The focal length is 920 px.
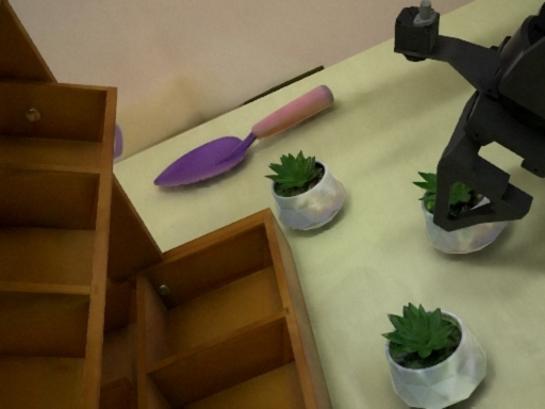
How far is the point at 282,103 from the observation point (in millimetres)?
1045

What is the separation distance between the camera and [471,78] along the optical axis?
2.013 feet

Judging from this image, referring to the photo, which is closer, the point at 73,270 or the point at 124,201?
the point at 73,270

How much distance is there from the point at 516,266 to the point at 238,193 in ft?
1.095

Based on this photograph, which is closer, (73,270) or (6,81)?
(73,270)

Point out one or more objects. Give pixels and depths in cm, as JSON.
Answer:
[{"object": "purple trowel", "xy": [312, 102], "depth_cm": 97.5}, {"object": "succulent", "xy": [311, 206], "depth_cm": 80.6}]

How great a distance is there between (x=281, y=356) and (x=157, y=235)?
11.09 inches

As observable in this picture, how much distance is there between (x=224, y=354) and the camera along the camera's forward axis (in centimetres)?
68.8

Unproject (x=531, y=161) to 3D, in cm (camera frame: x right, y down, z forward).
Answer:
(16.9, -2.8, 59.8)

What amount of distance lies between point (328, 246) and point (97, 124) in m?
0.228

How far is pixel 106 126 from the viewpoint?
0.649 meters

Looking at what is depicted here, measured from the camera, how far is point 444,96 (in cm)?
91.4

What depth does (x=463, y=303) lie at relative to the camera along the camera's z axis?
26.77 inches

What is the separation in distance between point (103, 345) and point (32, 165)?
0.887 feet

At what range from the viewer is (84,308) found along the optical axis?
19.26 inches

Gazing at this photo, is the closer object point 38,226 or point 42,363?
point 42,363

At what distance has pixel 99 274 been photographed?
0.501 metres

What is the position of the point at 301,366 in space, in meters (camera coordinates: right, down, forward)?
(0.020, 0.111, 0.626)
